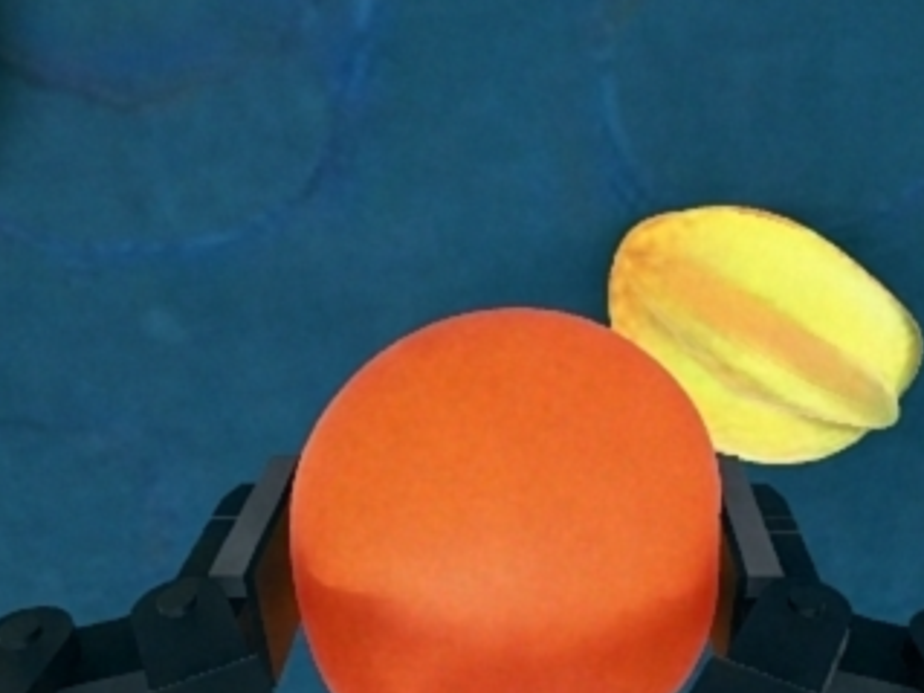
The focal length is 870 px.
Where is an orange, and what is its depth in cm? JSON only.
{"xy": [572, 543], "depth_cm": 11.6}
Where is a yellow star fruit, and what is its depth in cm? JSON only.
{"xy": [748, 360], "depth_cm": 22.7}
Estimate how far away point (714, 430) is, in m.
0.26
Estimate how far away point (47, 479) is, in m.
0.32
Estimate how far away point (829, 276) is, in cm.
23.5
